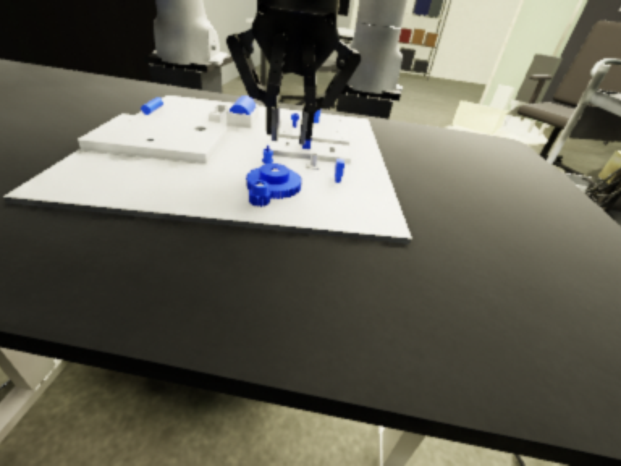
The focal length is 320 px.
Compute the depth of the spot at column 337, row 311 in camera coordinates. In centimetres, please. No need to be exact. Format: JSON

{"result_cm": 24}

State how much farther from the camera the spot at column 167, row 143 is than the spot at column 223, row 237. In centimetres, please. No need to be exact. Format: JSON

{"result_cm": 10}

Please tell me the depth of the spot at column 489, row 461 as seen from the camera. In centimetres, please. No need to be exact. Format: JSON

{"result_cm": 90}

What is the depth value of the spot at column 275, row 75, in centimetres? No need to be exact. Format: JSON

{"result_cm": 32}

Is the spot at column 207, row 211 farther from the camera than the spot at column 380, row 173, or is it the other way around? Format: JSON

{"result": "spot at column 380, row 173"}

Judging from the image, how far is the spot at column 380, row 173 from the spot at column 337, row 311, in centimetres? No need to be exact. Format: JSON

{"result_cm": 24}

